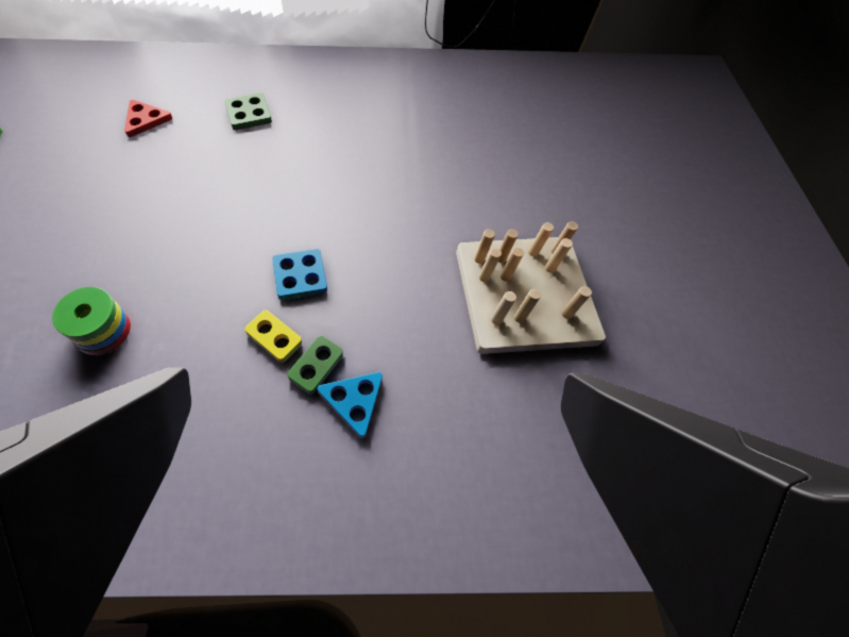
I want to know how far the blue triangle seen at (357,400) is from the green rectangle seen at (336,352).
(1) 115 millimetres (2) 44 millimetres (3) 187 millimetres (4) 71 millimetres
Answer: 2
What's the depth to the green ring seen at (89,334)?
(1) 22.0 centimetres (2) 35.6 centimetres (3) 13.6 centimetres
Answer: 2
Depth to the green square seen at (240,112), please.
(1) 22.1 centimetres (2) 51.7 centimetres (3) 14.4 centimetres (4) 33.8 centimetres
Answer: 2
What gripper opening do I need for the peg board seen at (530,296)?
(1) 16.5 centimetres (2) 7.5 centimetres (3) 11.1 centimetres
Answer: 3
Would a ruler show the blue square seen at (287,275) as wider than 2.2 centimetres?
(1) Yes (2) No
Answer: 1
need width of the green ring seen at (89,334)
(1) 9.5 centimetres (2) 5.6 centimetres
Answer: 2
